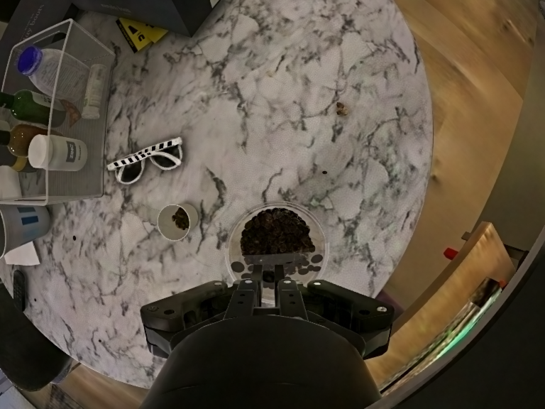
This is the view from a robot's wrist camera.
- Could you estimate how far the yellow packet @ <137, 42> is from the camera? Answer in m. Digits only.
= 0.34
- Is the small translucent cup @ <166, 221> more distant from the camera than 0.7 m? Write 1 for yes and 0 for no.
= 0
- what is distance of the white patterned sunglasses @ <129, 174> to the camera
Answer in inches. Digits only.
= 14
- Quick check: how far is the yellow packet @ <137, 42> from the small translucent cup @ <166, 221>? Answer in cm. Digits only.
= 30
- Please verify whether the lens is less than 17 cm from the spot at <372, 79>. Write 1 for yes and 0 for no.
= 0
